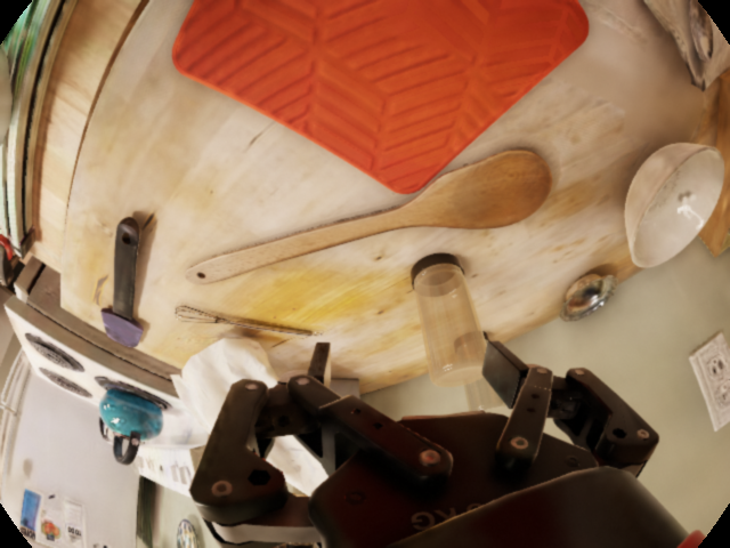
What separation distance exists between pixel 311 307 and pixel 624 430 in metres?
0.282

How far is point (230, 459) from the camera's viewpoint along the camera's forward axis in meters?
0.060

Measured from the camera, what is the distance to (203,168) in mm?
175

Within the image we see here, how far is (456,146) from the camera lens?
0.173 metres

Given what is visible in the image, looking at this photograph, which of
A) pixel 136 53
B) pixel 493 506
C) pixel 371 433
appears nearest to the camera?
pixel 493 506

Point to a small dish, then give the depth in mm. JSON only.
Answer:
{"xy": [598, 291], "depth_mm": 305}

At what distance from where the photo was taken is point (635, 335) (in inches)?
10.99

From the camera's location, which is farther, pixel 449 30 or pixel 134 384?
pixel 134 384

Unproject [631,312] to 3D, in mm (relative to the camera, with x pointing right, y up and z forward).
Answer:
(376, -54, 297)

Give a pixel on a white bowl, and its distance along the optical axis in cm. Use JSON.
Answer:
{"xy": [667, 177], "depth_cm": 12.7}

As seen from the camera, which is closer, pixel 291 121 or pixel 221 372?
pixel 291 121

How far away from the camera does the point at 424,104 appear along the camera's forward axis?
152 millimetres

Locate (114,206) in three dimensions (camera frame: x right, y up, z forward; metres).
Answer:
(-0.212, 0.057, 0.184)

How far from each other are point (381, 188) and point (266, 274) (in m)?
0.133

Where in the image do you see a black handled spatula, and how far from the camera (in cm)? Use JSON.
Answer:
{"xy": [121, 312], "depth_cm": 28.2}

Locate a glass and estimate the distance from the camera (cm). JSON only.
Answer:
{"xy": [437, 289], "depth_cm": 23.0}

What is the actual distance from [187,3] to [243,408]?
0.198 metres

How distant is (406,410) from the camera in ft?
1.536

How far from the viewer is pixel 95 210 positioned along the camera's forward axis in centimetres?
18.3

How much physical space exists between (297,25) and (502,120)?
136 millimetres

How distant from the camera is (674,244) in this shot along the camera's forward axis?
7.57 inches

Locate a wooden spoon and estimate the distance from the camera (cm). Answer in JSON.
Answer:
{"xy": [526, 174], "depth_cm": 18.5}

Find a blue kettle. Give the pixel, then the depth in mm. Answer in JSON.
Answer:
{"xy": [132, 421], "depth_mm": 507}
